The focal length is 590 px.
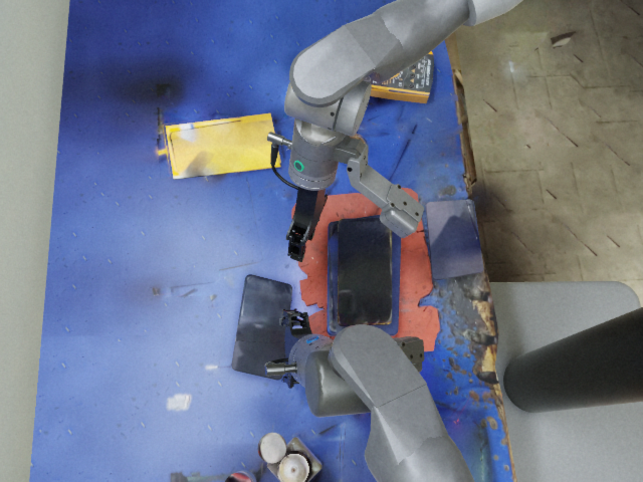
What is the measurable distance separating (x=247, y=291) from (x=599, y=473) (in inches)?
36.35

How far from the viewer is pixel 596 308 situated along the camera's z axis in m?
1.38

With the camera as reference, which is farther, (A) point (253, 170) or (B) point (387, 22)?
(A) point (253, 170)

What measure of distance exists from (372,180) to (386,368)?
26.8cm

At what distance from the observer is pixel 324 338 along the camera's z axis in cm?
59.4

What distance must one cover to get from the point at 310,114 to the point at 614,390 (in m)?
0.64

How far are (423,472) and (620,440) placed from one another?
106.9cm

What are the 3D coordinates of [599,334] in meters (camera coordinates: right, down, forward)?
(0.425, 0.144, 0.898)

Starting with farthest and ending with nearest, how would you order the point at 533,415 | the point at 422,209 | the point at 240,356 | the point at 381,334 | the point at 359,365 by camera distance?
the point at 533,415 > the point at 240,356 > the point at 422,209 > the point at 381,334 > the point at 359,365

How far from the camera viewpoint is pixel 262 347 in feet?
2.71

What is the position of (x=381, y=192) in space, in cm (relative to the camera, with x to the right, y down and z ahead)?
(6.9, -5.6, 67.6)

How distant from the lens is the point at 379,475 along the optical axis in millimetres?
455

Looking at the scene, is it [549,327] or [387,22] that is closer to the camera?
[387,22]

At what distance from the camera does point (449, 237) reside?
884mm

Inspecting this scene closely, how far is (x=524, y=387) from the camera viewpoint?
1.20 m

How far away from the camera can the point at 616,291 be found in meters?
1.39

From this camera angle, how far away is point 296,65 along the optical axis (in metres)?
0.56
